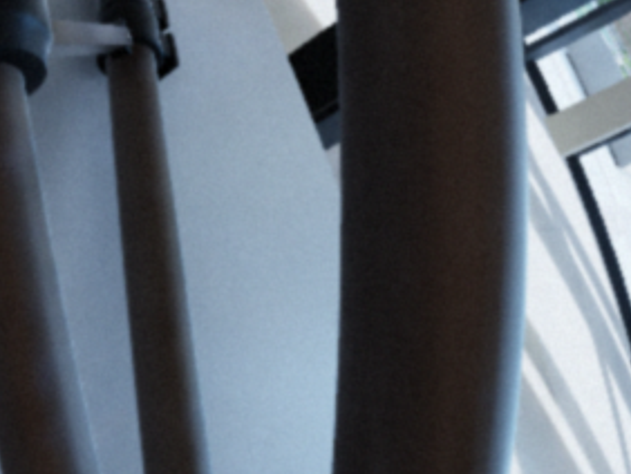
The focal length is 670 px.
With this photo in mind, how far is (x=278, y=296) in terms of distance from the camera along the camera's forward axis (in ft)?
0.94

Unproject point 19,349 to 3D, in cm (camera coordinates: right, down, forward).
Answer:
(-4.8, 1.8, 10.1)

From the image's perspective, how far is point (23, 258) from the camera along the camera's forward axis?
10.5cm

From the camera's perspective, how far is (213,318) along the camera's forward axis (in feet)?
0.82

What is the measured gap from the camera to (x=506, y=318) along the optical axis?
5.9 cm

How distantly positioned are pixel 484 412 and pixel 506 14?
0.04m

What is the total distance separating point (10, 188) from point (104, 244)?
0.385 feet

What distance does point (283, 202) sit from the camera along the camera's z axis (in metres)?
0.31

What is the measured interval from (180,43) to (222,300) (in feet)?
0.42

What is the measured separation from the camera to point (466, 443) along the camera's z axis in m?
0.06

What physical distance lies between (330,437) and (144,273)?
12.9 centimetres

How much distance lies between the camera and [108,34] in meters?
0.20

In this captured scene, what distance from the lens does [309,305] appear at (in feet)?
0.98

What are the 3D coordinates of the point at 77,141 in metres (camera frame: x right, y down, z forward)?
(-0.085, -0.036, 0.231)

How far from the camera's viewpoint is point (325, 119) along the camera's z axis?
49.8cm

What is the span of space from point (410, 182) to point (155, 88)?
192mm

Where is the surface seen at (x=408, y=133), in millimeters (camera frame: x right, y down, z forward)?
(8, -9, 58)

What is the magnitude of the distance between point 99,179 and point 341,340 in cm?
18.9
